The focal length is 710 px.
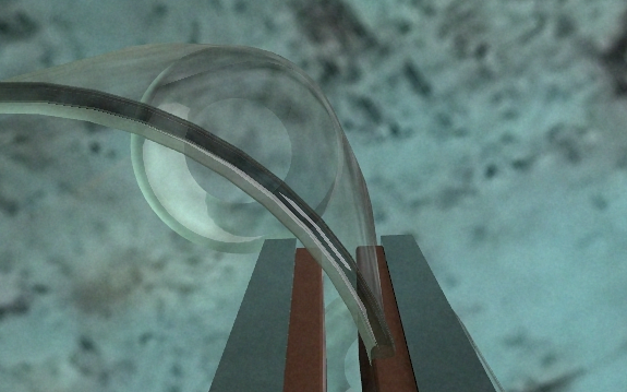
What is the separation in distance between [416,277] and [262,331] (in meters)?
0.018

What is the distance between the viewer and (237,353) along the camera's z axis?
0.058 m

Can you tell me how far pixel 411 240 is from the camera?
0.081 metres

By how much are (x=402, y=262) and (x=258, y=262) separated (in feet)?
0.051

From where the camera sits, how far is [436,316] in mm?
62

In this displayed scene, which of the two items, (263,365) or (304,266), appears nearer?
(263,365)

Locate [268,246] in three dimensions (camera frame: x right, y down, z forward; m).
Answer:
(-0.005, 0.006, 0.081)

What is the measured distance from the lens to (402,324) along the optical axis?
6.1 centimetres

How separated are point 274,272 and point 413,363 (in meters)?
0.023

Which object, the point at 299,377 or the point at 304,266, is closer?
the point at 299,377

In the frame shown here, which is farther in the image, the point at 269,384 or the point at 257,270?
the point at 257,270

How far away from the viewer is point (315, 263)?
0.077 m

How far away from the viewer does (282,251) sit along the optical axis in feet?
0.261

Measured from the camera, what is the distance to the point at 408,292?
0.068 metres

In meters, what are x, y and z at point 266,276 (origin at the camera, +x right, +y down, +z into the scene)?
(-0.005, 0.008, 0.073)

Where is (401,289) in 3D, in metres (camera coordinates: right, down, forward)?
(0.009, 0.009, 0.068)

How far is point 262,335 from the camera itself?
0.198ft

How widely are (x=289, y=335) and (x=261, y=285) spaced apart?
0.010 metres

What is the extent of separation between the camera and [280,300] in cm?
6.7
